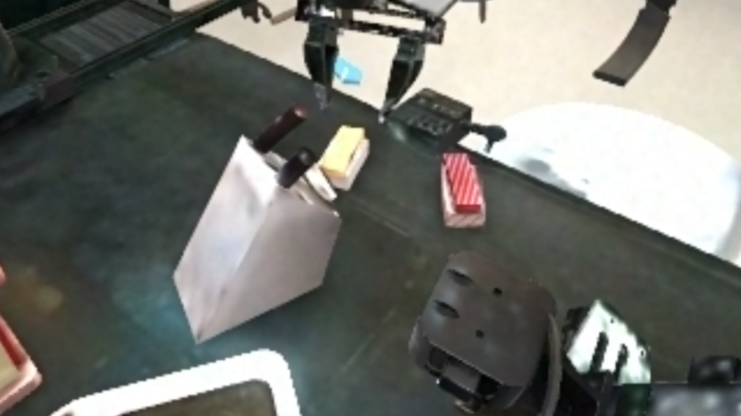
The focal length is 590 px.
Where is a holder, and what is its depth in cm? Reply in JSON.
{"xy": [245, 240], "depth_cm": 45.0}
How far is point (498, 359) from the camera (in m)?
0.222
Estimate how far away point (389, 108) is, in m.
0.589
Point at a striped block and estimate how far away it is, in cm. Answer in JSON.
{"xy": [468, 191], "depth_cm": 56.5}
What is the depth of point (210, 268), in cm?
48.0
